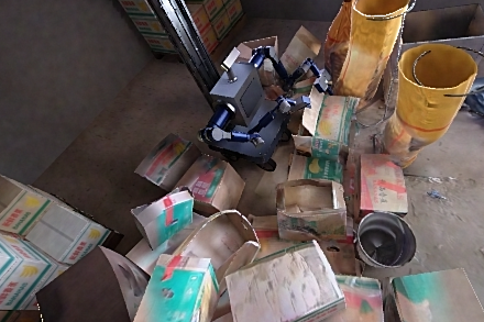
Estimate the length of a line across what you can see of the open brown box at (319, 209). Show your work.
Physical size ≈ 39.2 cm
Edge pixels: (277, 209), (346, 209)
Size in the image = 346 - 277 = 69 px
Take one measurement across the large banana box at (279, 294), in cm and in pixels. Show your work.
Physical size ≈ 44.6 cm
Edge pixels: (232, 318), (331, 269)
Size in the image = √((331 - 232)² + (318 - 269)²) = 110 px
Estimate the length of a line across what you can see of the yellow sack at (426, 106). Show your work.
Physical size ≈ 31.8 cm
Edge pixels: (397, 92), (453, 120)
Size in the image = √((453 - 397)² + (120 - 92)²) = 63 px
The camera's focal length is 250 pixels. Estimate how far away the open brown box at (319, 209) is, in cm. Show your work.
Depth = focal length · physical size / size in the image = 250 · 39.2 / 69 = 142.0 cm
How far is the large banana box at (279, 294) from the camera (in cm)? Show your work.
Depth = focal length · physical size / size in the image = 250 · 44.6 / 110 = 101.4 cm
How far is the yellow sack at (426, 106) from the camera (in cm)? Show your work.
Depth = focal length · physical size / size in the image = 250 · 31.8 / 63 = 126.2 cm
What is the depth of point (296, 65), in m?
1.961
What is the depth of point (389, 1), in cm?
159.3
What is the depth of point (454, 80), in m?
1.289
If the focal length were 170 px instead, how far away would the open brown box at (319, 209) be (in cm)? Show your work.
Depth = focal length · physical size / size in the image = 170 · 39.2 / 69 = 96.6 cm
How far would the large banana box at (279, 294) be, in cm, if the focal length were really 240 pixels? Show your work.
Depth = focal length · physical size / size in the image = 240 · 44.6 / 110 = 97.3 cm
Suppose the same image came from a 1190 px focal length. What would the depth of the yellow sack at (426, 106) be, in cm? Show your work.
Depth = focal length · physical size / size in the image = 1190 · 31.8 / 63 = 600.7 cm
